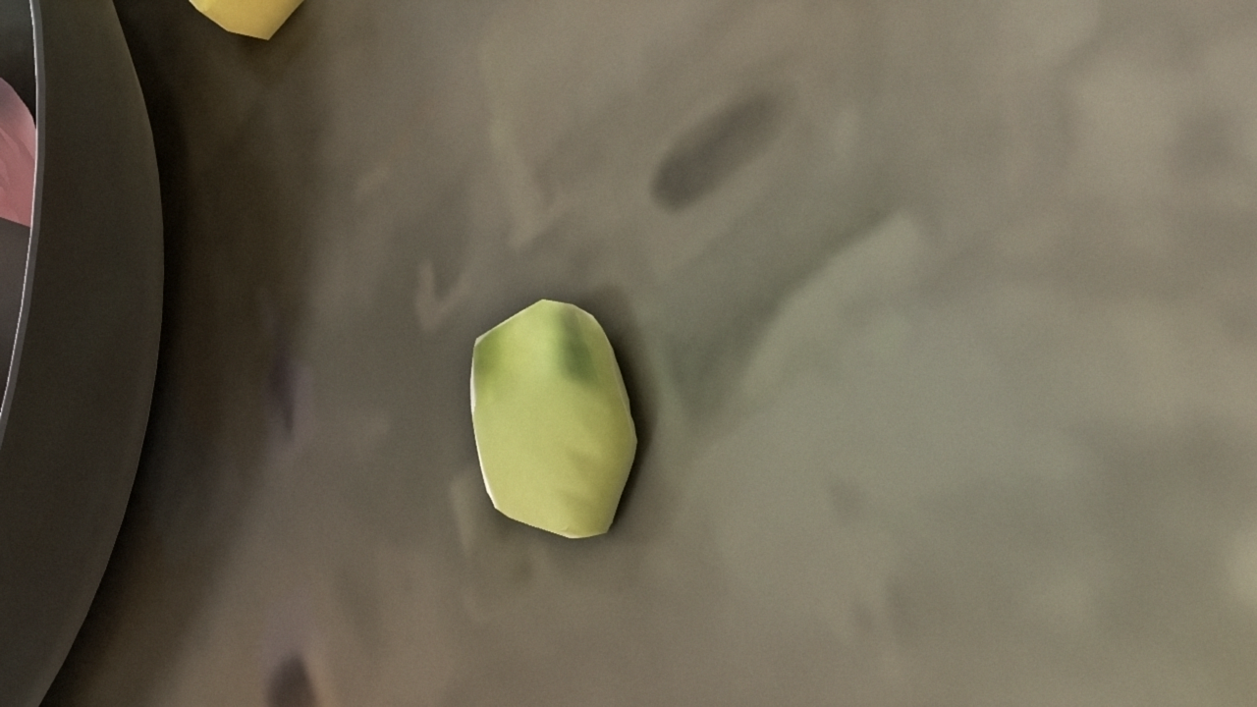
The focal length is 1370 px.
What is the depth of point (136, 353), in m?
0.23
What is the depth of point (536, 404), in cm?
19.0
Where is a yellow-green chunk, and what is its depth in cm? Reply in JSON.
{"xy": [563, 357], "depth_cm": 19.1}
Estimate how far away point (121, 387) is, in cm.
22.8
